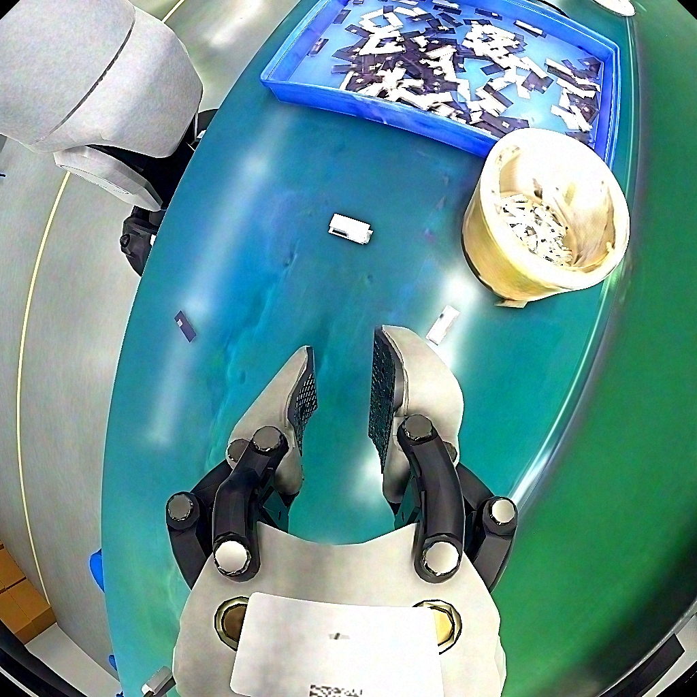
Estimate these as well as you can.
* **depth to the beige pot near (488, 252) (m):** 0.20
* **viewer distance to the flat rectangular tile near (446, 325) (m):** 0.26
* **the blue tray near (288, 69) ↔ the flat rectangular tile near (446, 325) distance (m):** 0.31
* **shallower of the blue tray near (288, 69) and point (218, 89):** blue tray near (288, 69)
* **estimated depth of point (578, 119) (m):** 0.22
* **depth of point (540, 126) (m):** 0.23
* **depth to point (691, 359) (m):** 0.24
